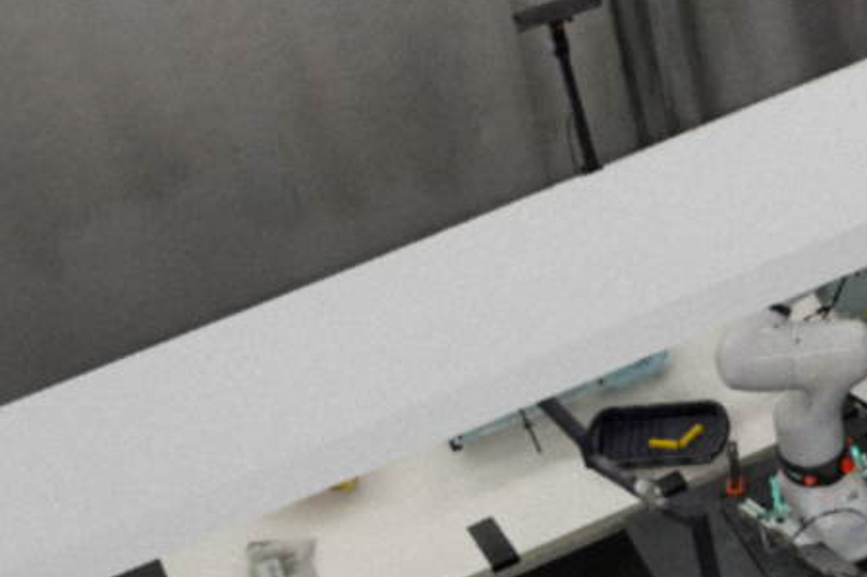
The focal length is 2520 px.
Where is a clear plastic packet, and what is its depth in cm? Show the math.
Pixel: (267, 572)
Endpoints: (237, 569), (312, 562)
Apparent size = √((312 - 237)² + (569 - 562)²) = 75 px
Real size ≈ 13.5 cm
Distance = focal length · real size / apparent size = 2520 · 13.5 / 75 = 453.6 cm
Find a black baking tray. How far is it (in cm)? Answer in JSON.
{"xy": [618, 429], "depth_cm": 454.2}
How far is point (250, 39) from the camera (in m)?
5.191
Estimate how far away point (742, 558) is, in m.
4.243
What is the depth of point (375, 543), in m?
4.433
